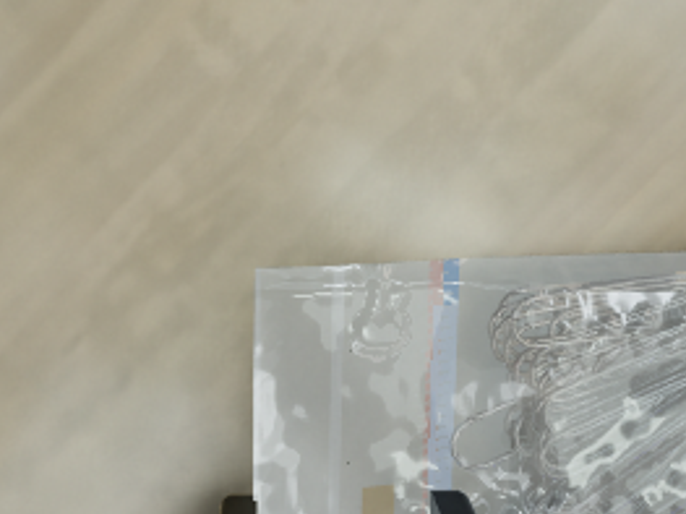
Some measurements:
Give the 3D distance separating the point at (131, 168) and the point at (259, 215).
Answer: 2.3 cm
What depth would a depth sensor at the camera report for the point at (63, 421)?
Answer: 12.2 cm
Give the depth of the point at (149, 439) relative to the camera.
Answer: 12.6 cm
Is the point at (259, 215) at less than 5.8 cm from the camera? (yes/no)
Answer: no
